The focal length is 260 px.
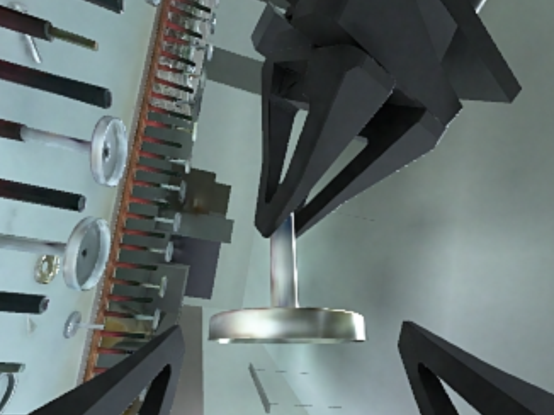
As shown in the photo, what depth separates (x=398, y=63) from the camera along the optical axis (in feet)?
0.30

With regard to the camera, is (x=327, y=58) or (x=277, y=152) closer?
(x=327, y=58)

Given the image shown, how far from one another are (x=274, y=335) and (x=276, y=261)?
43mm

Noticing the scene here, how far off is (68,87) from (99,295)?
27.89 inches

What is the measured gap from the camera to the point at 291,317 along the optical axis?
8.0 centimetres

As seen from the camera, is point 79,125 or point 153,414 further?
point 79,125

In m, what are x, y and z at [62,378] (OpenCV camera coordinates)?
(-0.551, 0.441, 0.573)

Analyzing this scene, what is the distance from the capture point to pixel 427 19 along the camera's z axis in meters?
0.09

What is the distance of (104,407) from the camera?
0.183 ft

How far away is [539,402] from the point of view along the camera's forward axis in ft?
0.18

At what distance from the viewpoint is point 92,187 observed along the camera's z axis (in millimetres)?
623

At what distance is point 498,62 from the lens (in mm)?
108

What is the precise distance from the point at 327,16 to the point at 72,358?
2.982 ft

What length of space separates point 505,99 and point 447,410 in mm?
119

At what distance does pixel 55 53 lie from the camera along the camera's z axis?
43.7 cm

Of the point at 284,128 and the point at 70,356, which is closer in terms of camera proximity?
the point at 284,128

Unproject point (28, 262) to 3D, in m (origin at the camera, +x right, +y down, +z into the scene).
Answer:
(-0.433, 0.102, 0.412)
